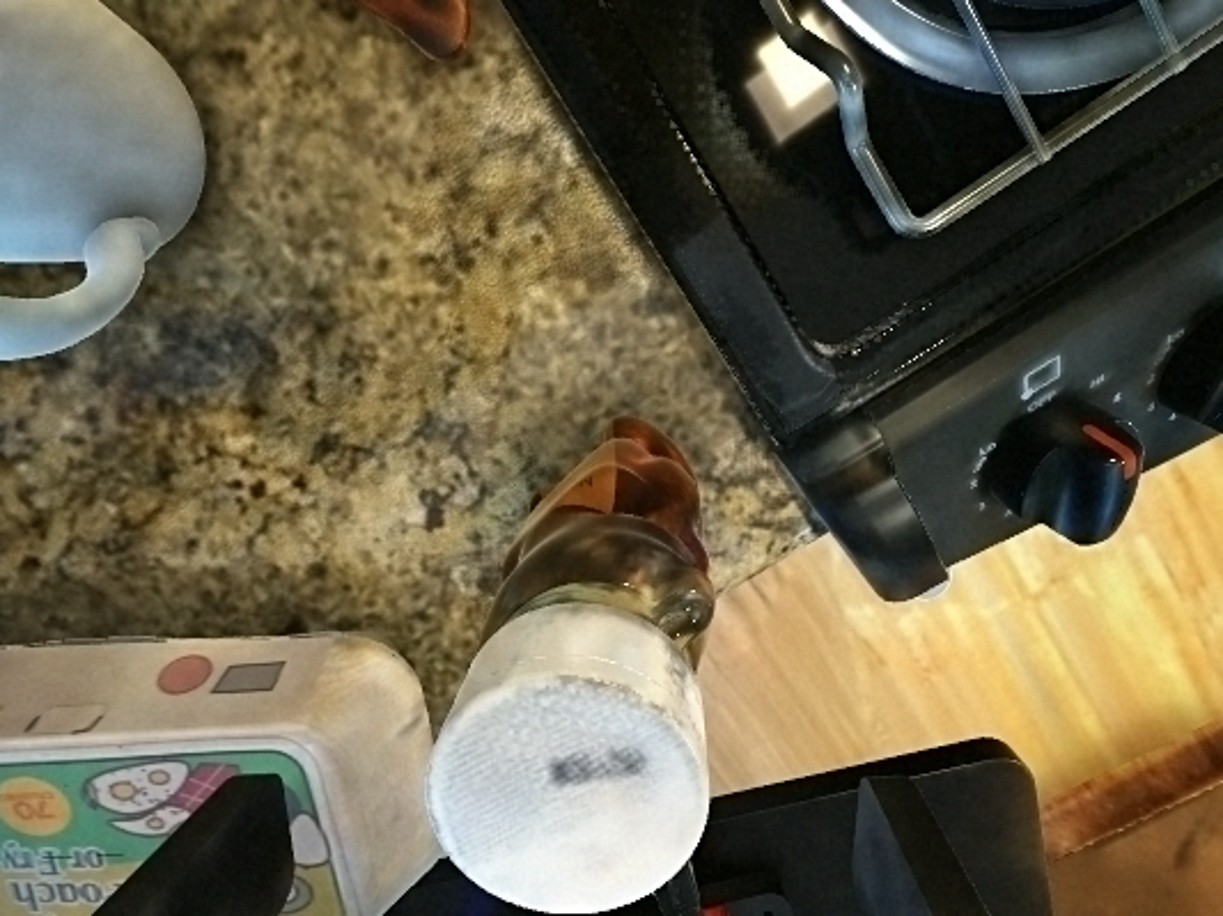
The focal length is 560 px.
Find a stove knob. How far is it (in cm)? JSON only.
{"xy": [1091, 460], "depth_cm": 18.9}
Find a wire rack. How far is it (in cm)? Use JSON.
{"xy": [792, 37], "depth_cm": 15.8}
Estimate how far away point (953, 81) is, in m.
0.18
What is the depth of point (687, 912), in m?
0.27
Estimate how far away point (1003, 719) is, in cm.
124.4
